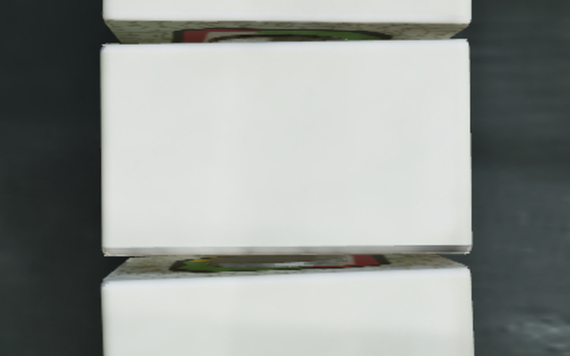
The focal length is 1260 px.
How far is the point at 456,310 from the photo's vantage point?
124 millimetres

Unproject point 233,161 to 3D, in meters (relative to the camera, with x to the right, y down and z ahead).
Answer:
(-0.005, -0.002, 0.123)

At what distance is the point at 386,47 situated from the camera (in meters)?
0.12

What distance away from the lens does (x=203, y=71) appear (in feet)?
0.40

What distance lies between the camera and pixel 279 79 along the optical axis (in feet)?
0.40

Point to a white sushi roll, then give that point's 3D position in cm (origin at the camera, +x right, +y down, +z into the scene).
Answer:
(319,154), at (0.3, -0.2, 12.3)

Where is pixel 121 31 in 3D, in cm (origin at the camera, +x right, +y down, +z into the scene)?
(-1.7, -1.6, 13.2)

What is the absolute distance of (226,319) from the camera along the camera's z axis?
123 mm

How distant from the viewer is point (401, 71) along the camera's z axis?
123mm

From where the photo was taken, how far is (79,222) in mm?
181

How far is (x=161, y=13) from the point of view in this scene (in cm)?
12.2
